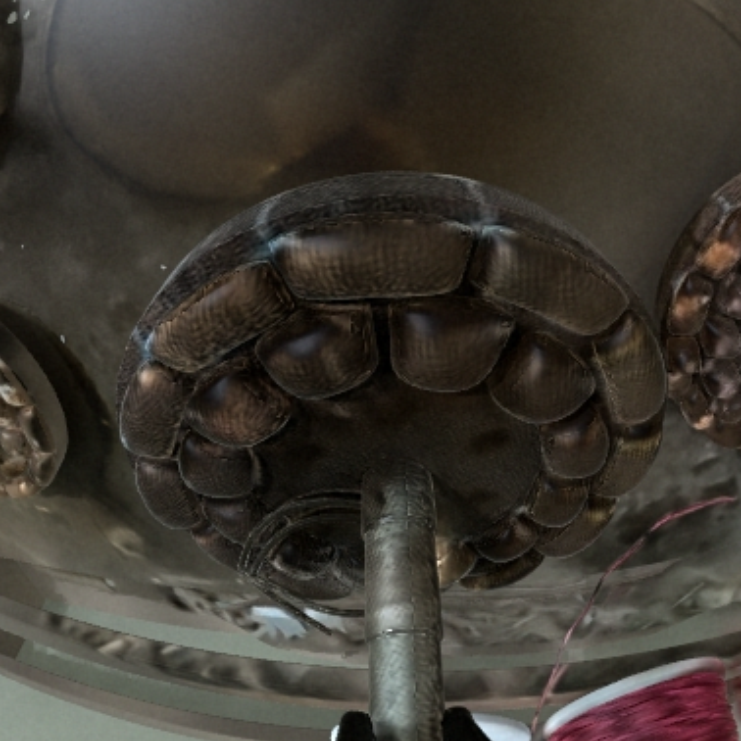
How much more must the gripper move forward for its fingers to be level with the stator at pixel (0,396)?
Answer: Roughly 10.6 cm
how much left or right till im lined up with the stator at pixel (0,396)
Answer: Left by 18.1 cm
